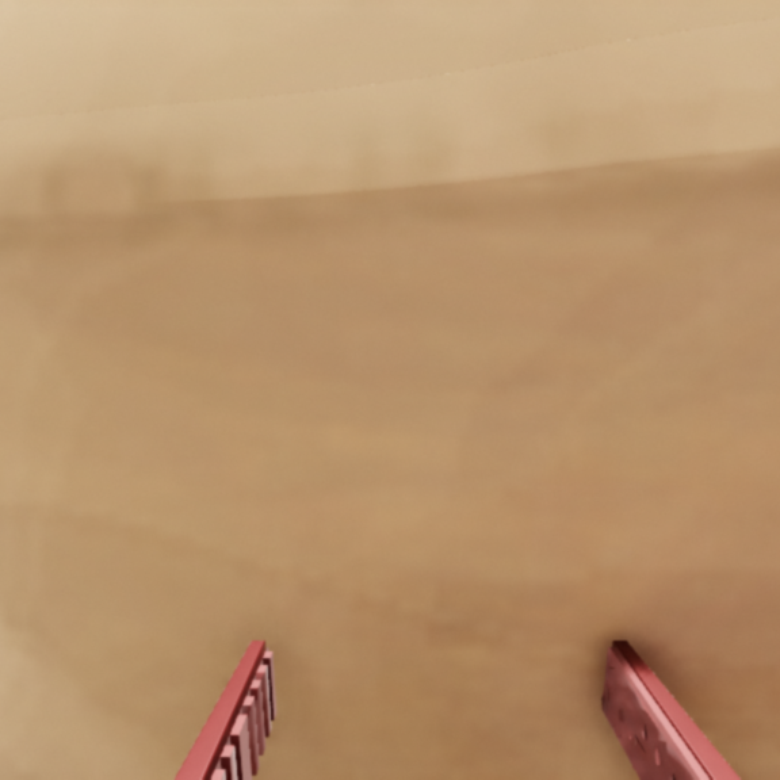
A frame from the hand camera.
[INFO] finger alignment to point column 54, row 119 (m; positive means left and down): [0.121, -0.164]
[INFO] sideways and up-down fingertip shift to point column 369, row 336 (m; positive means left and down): [0.020, -0.096]
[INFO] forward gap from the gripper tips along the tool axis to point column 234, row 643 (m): 0.021
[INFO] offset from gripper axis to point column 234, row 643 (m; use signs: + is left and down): [0.069, 0.011]
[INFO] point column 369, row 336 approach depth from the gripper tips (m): 0.019
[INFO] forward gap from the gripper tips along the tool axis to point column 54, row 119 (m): 0.036
